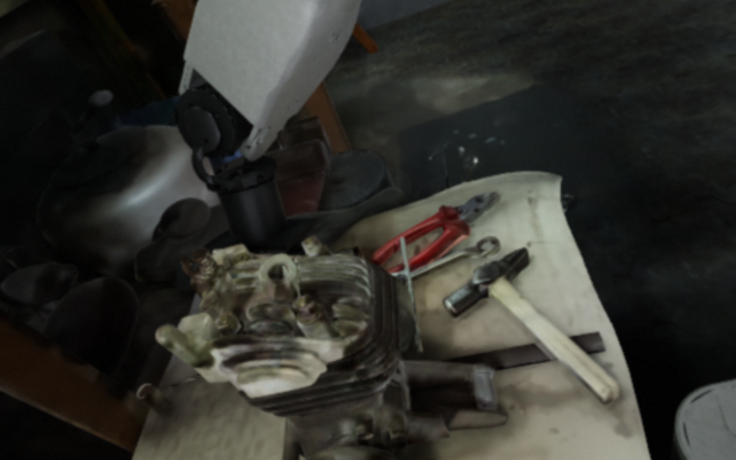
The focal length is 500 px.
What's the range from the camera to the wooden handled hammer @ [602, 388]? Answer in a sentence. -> Judging by eye, the wooden handled hammer @ [602, 388] is 39.1 cm from the camera.
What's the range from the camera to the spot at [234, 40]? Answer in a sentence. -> Judging by eye, the spot at [234, 40] is 38.4 cm from the camera.
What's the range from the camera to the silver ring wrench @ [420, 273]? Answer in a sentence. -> Judging by eye, the silver ring wrench @ [420, 273] is 55.3 cm from the camera.
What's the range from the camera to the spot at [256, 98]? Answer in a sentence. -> Judging by eye, the spot at [256, 98] is 40.5 cm from the camera.
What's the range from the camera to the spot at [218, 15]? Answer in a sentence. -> Judging by eye, the spot at [218, 15] is 37.9 cm from the camera.
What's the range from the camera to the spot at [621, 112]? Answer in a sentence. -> Judging by eye, the spot at [621, 112] is 117.4 cm from the camera.
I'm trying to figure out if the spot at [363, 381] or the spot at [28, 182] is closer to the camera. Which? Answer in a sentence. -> Of the spot at [363, 381] and the spot at [28, 182], the lower depth value goes to the spot at [363, 381].
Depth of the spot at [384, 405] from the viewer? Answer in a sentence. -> The z-distance from the camera to the spot at [384, 405] is 36.4 cm.
